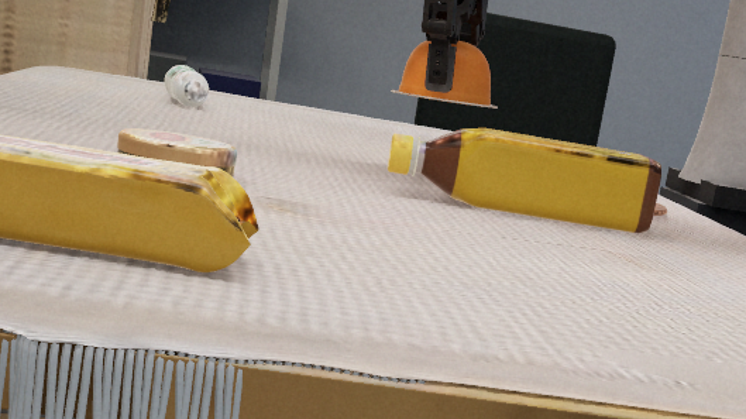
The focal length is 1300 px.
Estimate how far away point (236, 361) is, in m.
0.449
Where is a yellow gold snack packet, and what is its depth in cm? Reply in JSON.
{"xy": [186, 196], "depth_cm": 56.6}
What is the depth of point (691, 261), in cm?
90.8
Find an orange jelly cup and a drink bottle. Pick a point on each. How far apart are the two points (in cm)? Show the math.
Orange jelly cup: at (474, 81), depth: about 108.1 cm
Drink bottle: at (560, 196), depth: about 98.9 cm
Offset in the image plane: about 12.8 cm
Depth offset = 108.1 - 98.9 = 9.2 cm
Distance = sqrt(offset in the image plane^2 + depth offset^2) = sqrt(12.8^2 + 9.2^2) = 15.8 cm
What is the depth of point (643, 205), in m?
0.997
